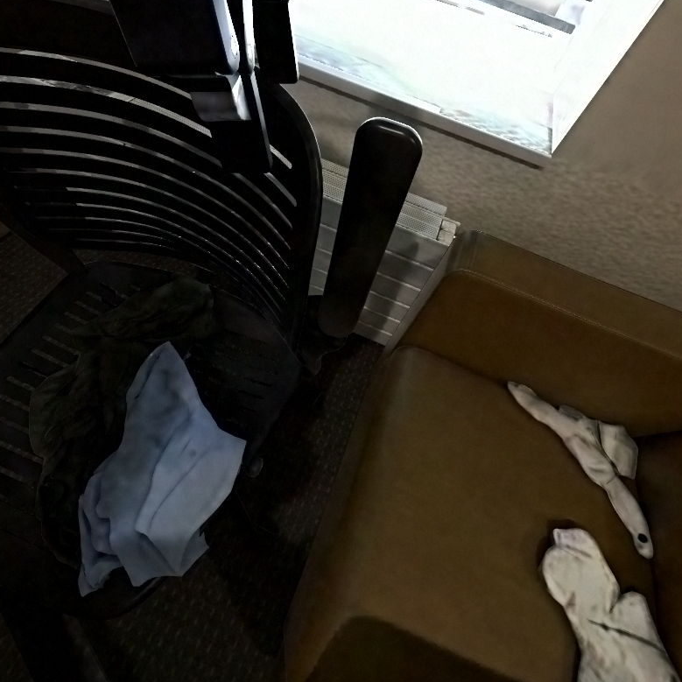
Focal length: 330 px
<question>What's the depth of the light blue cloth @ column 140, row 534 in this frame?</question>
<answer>428 millimetres.</answer>
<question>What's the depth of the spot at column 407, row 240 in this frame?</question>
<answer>651 millimetres.</answer>
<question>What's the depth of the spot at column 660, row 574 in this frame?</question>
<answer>566 millimetres.</answer>
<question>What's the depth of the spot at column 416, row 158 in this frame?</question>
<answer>243 millimetres.</answer>
